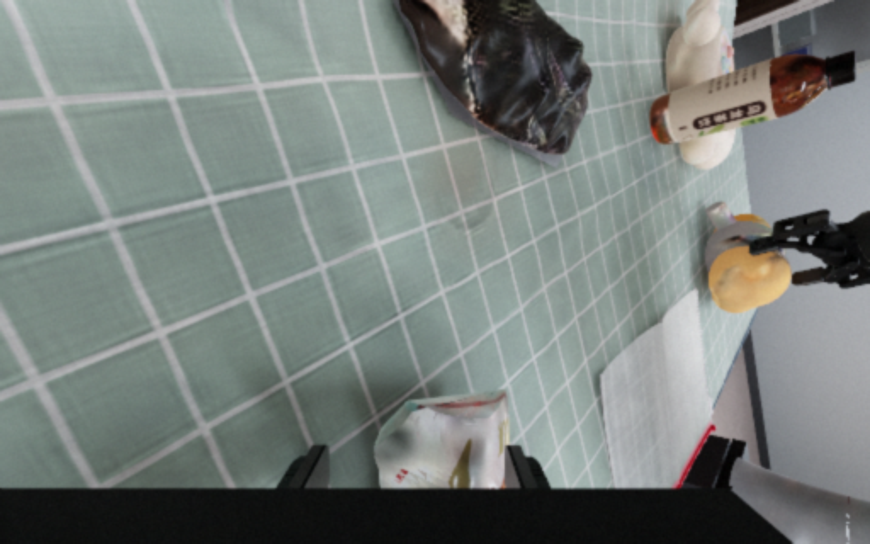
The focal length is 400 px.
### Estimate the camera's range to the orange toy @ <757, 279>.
About 583 millimetres

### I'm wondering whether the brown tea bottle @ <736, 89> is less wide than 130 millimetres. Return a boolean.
True

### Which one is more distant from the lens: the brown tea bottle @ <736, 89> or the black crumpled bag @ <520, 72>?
The brown tea bottle

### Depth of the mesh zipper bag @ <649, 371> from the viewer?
About 502 millimetres

